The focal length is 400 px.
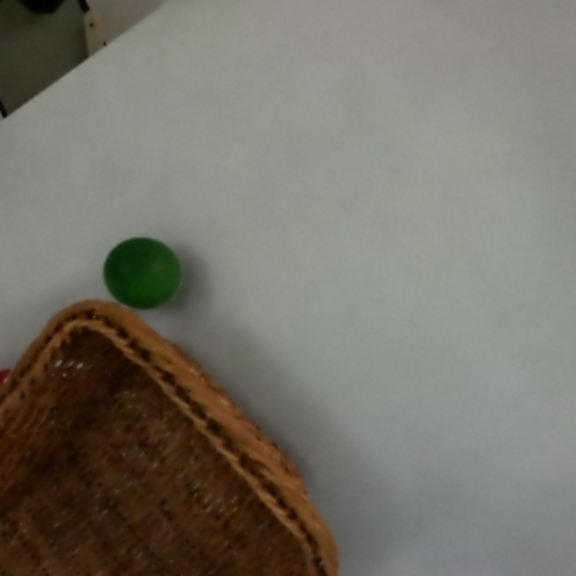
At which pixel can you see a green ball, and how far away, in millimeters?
(143, 271), 232 millimeters

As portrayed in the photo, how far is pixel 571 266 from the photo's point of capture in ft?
0.661

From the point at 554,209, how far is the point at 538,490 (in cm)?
15.5

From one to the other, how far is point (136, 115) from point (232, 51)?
0.077 m

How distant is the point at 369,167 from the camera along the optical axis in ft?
0.769

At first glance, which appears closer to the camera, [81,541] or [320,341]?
[320,341]

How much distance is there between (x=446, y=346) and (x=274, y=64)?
20.0 centimetres

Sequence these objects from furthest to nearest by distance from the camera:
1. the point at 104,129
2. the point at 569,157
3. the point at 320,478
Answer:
the point at 104,129 → the point at 320,478 → the point at 569,157

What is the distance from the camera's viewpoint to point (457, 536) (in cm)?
21.7

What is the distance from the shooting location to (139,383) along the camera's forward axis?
0.846 ft

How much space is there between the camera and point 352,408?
0.775ft

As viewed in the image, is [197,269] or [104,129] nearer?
[197,269]

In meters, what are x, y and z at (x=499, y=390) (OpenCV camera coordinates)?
(0.119, 0.058, 0.211)

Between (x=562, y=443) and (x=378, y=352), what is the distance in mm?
111

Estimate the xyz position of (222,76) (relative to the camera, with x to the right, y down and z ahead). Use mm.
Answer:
(-40, -133, 263)

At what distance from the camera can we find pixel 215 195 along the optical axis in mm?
264

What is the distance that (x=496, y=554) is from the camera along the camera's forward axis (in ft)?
0.691

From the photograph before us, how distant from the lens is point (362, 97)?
236mm
